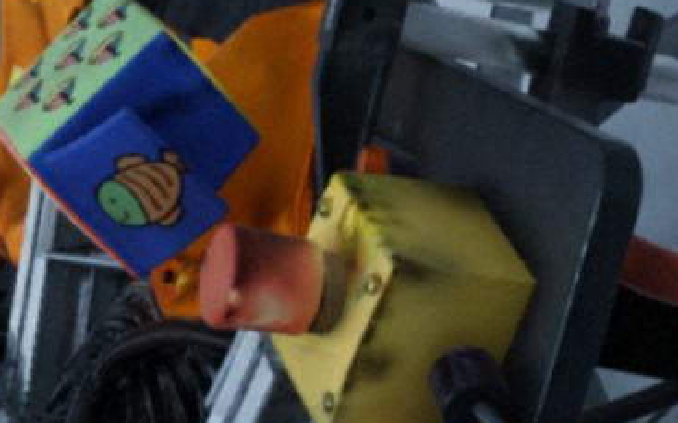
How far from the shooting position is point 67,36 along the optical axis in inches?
48.57

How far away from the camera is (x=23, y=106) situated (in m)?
1.208

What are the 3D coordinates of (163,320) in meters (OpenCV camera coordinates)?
(-0.072, 0.045, 1.225)

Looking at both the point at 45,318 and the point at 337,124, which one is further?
the point at 45,318

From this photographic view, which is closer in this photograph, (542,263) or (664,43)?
(542,263)

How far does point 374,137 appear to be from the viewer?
46.27 inches

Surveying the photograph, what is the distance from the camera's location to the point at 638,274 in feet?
3.914

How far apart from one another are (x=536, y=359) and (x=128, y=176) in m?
0.217

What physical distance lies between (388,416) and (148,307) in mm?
298

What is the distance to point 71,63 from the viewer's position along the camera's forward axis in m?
1.207

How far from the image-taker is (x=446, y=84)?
113.1cm

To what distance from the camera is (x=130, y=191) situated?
1172 mm

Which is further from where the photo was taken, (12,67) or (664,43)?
(664,43)

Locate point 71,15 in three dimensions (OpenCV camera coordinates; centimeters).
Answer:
(-13.5, -9.9, 149.6)

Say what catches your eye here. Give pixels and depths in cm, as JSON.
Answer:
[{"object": "yellow emergency stop box", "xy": [420, 302], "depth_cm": 102.4}, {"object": "bar clamp", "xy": [603, 71], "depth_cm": 116.2}, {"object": "colourful plush cube", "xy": [100, 146], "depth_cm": 116.1}]

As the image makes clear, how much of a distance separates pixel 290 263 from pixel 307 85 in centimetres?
19.0

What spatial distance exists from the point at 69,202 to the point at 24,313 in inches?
8.37

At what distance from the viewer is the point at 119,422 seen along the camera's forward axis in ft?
4.032
